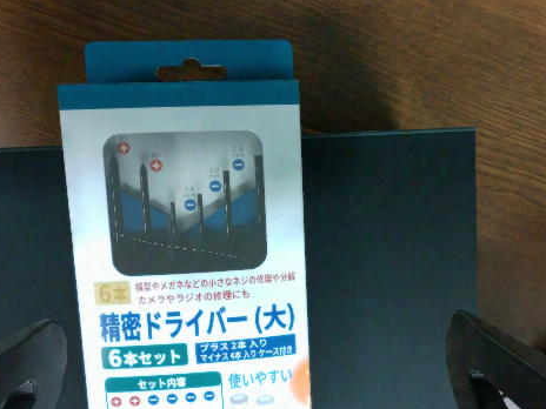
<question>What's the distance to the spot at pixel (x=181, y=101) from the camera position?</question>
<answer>11 cm</answer>
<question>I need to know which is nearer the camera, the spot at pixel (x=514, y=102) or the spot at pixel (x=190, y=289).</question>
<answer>the spot at pixel (x=190, y=289)</answer>
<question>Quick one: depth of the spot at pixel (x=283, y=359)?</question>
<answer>12 cm</answer>
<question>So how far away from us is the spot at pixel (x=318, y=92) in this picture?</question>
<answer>21 cm</answer>
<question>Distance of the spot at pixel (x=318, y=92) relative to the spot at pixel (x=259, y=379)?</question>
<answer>16 cm</answer>
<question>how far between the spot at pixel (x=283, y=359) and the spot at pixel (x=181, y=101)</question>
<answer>9 cm</answer>
